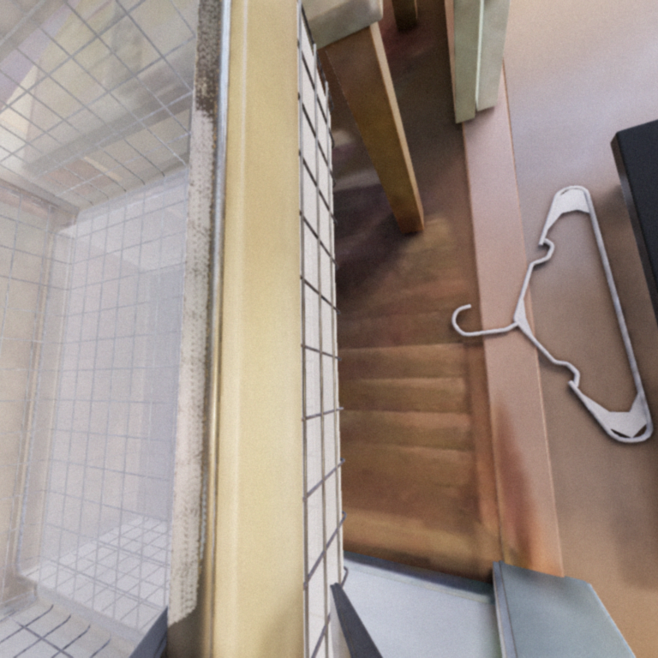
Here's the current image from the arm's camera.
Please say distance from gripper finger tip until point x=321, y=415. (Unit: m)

0.103

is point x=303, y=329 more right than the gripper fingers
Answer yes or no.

yes

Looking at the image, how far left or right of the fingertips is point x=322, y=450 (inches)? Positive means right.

1.1

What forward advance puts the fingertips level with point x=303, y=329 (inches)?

2.5

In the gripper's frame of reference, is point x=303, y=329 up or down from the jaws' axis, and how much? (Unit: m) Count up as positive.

0.086

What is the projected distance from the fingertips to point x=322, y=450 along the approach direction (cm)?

8.9

